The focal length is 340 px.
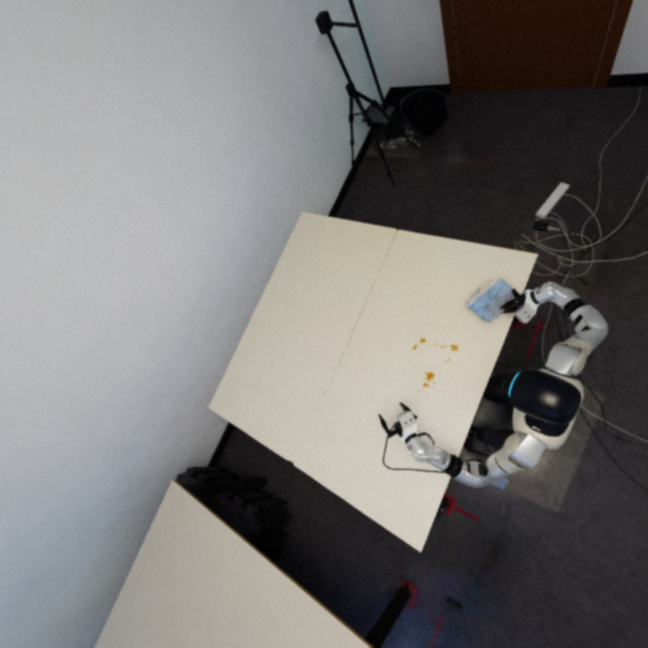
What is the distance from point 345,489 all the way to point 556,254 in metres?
1.810

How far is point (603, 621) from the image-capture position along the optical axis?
1.499m

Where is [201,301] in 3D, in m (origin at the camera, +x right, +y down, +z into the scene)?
(-0.726, -0.136, 2.045)

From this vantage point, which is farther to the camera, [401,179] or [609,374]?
[401,179]

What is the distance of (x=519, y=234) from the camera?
7.128ft

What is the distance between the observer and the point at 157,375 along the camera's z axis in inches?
76.83

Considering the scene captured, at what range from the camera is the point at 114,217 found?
1.527 meters

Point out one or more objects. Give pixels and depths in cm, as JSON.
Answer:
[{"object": "tripod", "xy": [325, 27], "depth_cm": 181.5}, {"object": "blue rag", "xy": [494, 295], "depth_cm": 135.7}, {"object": "black container", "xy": [426, 128], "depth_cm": 265.2}]

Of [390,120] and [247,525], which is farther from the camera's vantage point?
[390,120]

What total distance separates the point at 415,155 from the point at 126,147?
207.8cm

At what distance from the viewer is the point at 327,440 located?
1485 millimetres

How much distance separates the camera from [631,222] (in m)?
1.931

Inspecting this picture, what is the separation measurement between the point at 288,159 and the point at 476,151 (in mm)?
1372

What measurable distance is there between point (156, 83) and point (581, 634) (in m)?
3.054

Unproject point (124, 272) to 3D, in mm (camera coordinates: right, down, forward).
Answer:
(-949, -243, 1631)

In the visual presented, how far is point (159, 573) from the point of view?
1634 millimetres

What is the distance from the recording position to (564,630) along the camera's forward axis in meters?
1.541

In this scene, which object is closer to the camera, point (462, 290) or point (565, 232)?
point (462, 290)
